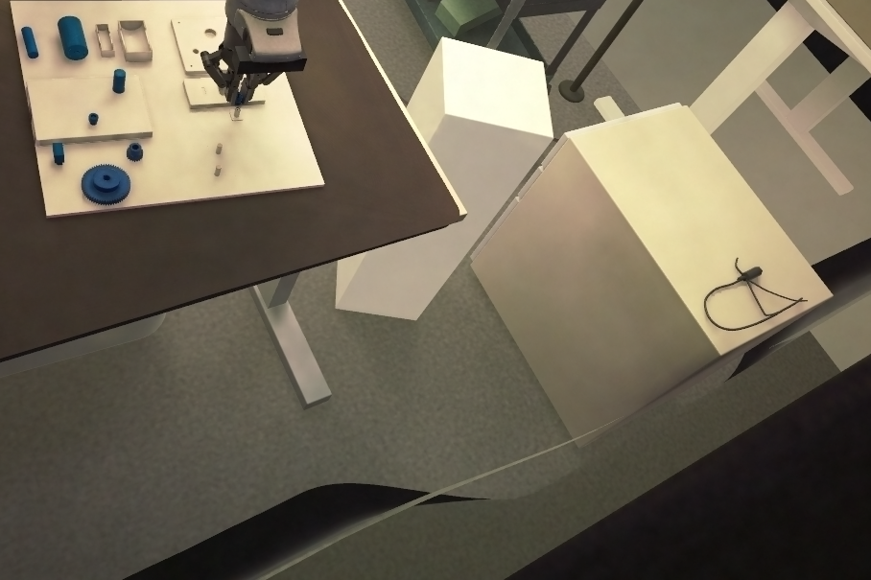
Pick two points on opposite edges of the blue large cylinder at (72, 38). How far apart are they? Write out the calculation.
Real size ~ 6.6 cm
Endpoints: (67, 16), (78, 60)
Apparent size = sqrt((78 - 67)**2 + (60 - 16)**2) = 45 px
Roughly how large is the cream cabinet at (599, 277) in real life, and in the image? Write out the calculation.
Real size ~ 69.3 cm
Endpoints: (511, 334), (747, 184)
Apparent size = sqrt((747 - 511)**2 + (334 - 184)**2) = 280 px
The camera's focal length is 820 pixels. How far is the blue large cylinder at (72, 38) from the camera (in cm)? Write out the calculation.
Depth = focal length * real size / apparent size = 820 * 6.6 / 45 = 120.3 cm
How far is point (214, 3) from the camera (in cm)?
136.3
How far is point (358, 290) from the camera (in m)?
2.020
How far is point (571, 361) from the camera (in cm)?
201.3
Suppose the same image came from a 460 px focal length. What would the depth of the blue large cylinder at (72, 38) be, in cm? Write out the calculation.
Depth = focal length * real size / apparent size = 460 * 6.6 / 45 = 67.5 cm
